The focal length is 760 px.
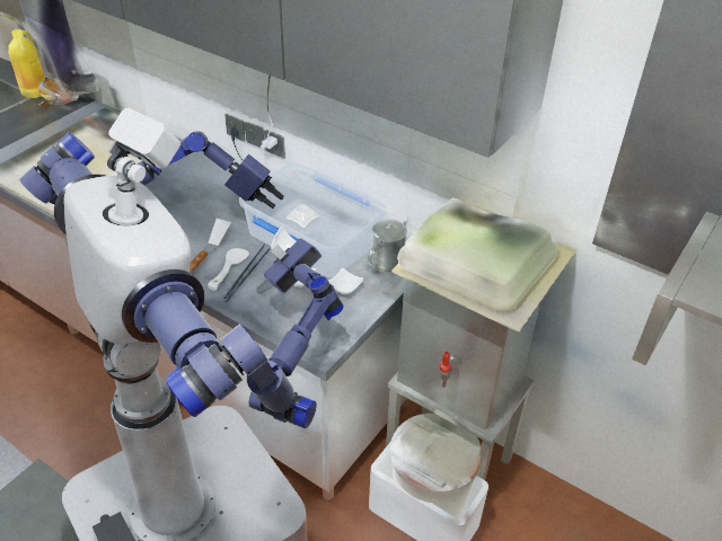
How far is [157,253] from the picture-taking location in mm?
1454

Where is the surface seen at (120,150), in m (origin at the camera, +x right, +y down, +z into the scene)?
(-0.471, -0.235, 1.481)

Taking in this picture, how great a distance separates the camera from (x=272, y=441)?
8.328ft

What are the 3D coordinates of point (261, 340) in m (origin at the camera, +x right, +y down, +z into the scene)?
(-0.286, 0.202, 2.173)

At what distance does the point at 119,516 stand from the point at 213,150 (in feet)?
3.578

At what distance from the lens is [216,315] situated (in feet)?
7.363

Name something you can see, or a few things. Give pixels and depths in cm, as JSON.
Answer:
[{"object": "white rice paddle", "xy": [238, 255], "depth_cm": 239.7}, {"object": "white square dish", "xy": [342, 285], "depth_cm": 230.7}, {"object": "steel jug", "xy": [386, 244], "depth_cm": 228.8}, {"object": "spatula", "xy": [217, 230], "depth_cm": 245.9}]

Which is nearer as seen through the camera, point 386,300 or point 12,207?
point 386,300

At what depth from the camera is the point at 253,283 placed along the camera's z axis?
7.600ft

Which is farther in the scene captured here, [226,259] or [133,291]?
[226,259]

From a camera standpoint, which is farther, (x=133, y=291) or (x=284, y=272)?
(x=284, y=272)

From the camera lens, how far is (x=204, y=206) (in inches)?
102.16

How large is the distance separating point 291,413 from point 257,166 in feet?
2.744

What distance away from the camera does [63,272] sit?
9.119 feet

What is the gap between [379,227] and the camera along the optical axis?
2308 millimetres

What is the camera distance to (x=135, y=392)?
1794mm

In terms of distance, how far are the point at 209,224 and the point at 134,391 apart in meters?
0.854

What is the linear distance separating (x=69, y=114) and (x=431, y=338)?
179.2 centimetres
